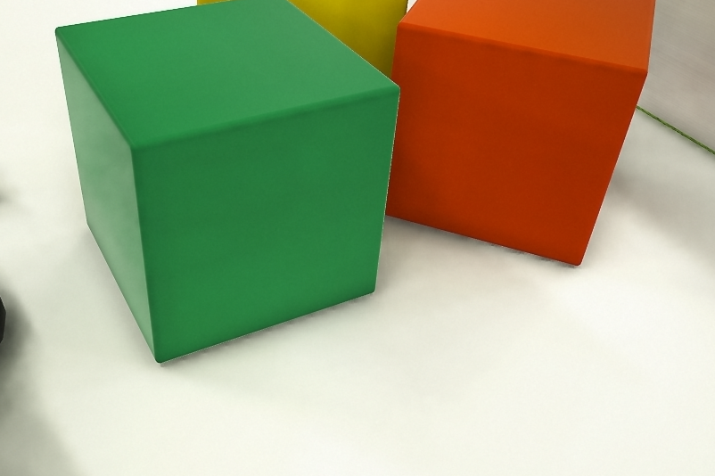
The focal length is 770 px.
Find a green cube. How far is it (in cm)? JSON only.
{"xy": [213, 222], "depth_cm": 13.5}
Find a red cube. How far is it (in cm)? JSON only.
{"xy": [538, 151], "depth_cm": 16.5}
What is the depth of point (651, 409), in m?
0.15
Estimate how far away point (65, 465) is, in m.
0.13
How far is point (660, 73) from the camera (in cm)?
23.0
